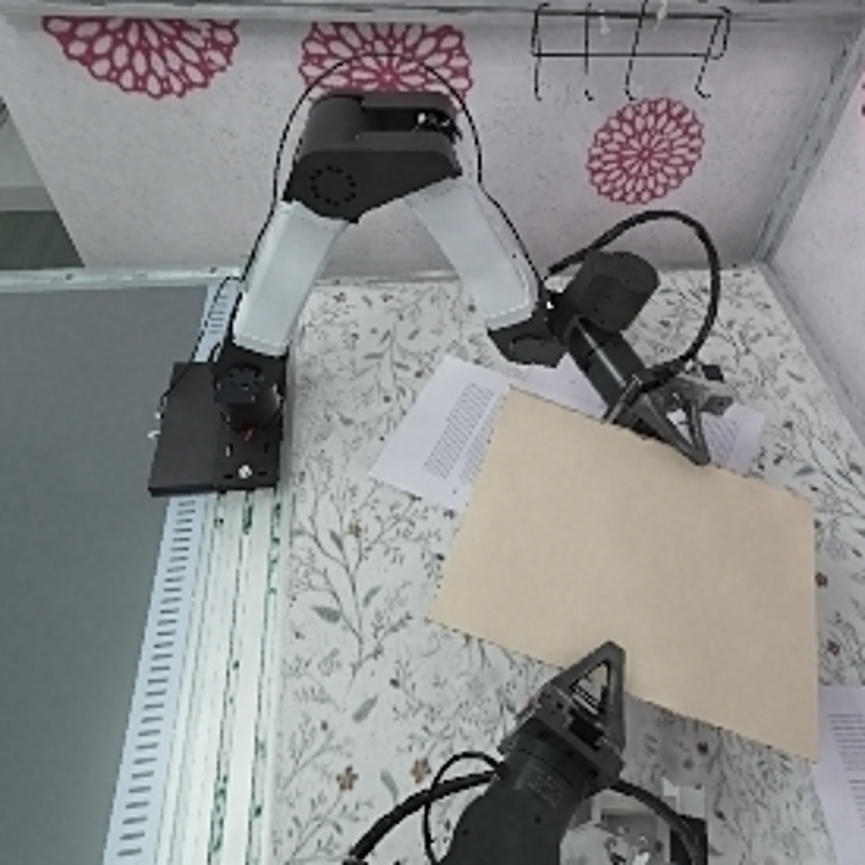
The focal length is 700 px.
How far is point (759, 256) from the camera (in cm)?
114.2
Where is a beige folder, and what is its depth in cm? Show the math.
Pixel: (627, 523)
Opposite edges: (468, 503), (817, 631)
Apparent size = √((817 - 468)² + (631 - 503)²) = 372 px
True size ≈ 31.1 cm
Depth = focal length · true size / apparent size = 700 · 31.1 / 372 = 58.5 cm
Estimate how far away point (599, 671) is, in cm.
51.9
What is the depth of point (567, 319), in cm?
69.4
